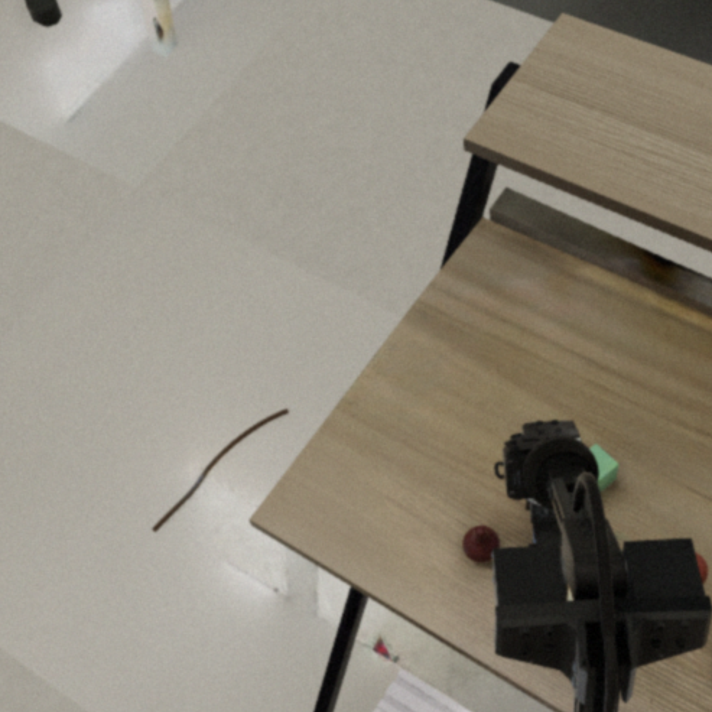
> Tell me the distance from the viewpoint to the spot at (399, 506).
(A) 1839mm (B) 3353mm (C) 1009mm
C
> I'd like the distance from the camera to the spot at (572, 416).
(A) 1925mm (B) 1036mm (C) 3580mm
B
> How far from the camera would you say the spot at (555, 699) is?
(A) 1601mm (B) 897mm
B
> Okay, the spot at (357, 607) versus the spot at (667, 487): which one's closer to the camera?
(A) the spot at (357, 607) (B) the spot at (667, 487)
B
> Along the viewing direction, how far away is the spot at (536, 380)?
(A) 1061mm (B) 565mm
A
